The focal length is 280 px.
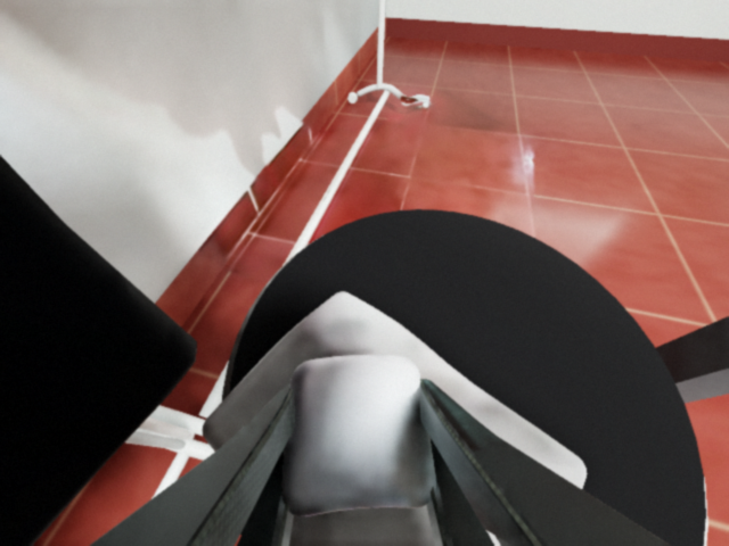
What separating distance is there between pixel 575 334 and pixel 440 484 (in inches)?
5.34

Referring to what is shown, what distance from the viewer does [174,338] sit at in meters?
0.17

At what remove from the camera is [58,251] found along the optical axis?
0.10 meters

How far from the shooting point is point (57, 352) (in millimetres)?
109

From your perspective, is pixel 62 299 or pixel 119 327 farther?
pixel 119 327

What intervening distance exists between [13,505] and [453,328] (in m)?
0.21

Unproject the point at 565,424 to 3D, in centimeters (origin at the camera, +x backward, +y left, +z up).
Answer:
(-13.4, -9.7, -7.3)

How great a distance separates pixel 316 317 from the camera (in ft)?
0.48

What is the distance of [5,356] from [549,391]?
0.23 metres

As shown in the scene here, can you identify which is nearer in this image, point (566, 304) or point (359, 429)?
point (359, 429)

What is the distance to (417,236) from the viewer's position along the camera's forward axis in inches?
8.17

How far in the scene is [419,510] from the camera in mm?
101

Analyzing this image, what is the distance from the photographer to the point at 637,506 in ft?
0.38

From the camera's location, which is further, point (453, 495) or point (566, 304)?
point (566, 304)

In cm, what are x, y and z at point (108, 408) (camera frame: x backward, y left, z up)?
(-13.6, 12.6, -6.7)

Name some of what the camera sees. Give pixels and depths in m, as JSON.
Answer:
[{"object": "white rack", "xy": [179, 441], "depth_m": 0.425}]

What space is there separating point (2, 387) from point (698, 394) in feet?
1.69

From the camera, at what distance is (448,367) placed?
0.13m
